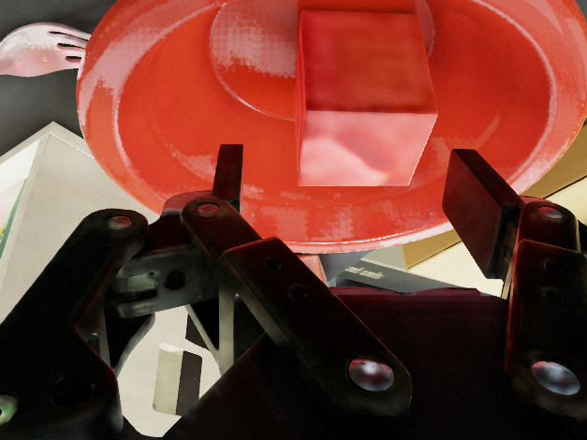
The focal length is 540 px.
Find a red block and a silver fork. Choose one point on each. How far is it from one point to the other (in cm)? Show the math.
Red block: at (382, 81), depth ≈ 19.1 cm
Silver fork: at (22, 44), depth ≈ 22.1 cm
Gap across the image ≈ 14.2 cm
Depth gap = 22.1 − 19.1 = 3.0 cm
Straight-line distance = √(gap across the image² + depth gap²) = √(14.2² + 3.0²) = 14.5 cm
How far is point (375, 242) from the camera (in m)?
0.252
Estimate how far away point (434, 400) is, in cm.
7.6
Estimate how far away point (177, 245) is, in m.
0.117
